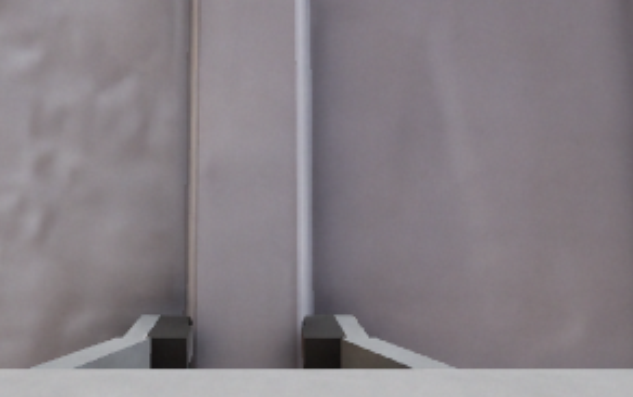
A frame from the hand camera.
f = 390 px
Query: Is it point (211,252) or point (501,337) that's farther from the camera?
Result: Point (501,337)
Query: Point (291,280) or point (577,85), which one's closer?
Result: Point (291,280)
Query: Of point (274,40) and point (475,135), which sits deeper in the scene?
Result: Point (475,135)
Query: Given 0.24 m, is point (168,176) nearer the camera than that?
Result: Yes
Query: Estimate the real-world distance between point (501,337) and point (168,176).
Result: 0.104 m
